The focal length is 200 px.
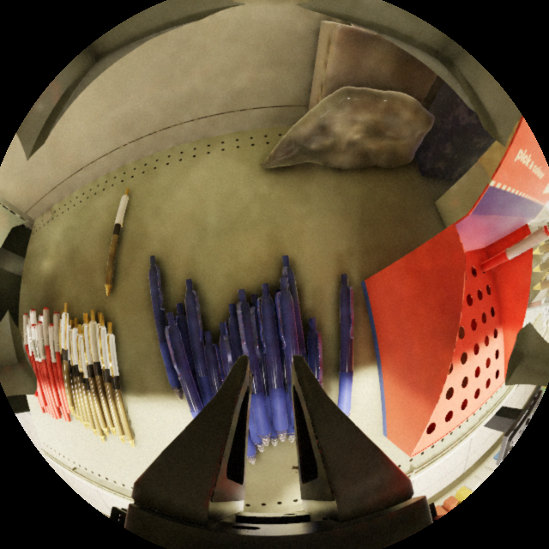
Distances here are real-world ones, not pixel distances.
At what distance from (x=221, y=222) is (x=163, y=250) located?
0.07 meters

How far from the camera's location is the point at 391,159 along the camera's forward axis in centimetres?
21.1

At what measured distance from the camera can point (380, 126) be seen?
0.15 metres

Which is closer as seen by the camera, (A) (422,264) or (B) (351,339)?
(A) (422,264)

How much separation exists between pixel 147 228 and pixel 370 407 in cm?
30.0

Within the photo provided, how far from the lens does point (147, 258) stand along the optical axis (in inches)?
7.35

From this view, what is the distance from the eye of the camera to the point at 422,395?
3.69 inches

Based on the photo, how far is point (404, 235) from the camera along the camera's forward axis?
0.20 metres

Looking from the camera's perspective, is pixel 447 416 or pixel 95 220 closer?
pixel 447 416

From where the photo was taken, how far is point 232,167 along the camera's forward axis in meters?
0.22

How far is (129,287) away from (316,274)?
0.19 metres

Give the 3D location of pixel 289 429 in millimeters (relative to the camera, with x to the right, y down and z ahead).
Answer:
(13, 130, 136)

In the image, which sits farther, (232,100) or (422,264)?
(232,100)

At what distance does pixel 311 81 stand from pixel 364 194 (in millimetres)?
164

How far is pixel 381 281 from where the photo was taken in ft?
0.47

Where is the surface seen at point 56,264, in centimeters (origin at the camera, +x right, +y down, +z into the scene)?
(-34.0, -1.5, 18.4)

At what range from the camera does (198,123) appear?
0.21m
